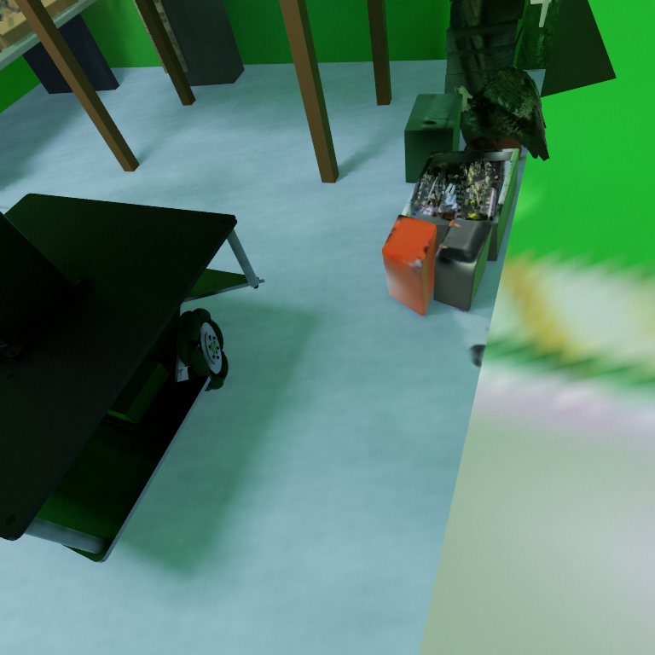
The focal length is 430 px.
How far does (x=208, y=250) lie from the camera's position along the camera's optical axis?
2.397 feet

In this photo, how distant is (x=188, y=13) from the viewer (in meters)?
1.71

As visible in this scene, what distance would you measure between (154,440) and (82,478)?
0.13 meters

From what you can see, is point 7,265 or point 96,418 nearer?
point 96,418

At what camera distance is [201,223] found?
0.78 meters

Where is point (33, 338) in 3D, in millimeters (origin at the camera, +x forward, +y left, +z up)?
(672, 460, -17)

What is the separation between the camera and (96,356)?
634 millimetres

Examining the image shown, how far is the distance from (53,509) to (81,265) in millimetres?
412

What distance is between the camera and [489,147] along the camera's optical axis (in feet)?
4.02

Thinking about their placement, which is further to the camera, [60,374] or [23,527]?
[60,374]

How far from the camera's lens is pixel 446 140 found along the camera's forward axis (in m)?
1.11

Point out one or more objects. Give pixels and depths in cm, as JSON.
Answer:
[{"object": "orange case", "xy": [415, 253], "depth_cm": 87.3}, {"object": "grey case", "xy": [455, 250], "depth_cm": 87.6}, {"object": "dark green case", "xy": [426, 124], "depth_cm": 112.6}]

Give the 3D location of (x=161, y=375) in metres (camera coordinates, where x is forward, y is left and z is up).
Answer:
(0.784, 0.303, -0.088)

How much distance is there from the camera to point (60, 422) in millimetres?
576

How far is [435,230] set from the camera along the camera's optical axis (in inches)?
35.85

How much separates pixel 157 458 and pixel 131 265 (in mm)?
331

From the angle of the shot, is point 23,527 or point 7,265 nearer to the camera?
point 23,527

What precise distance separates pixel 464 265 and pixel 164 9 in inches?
67.64
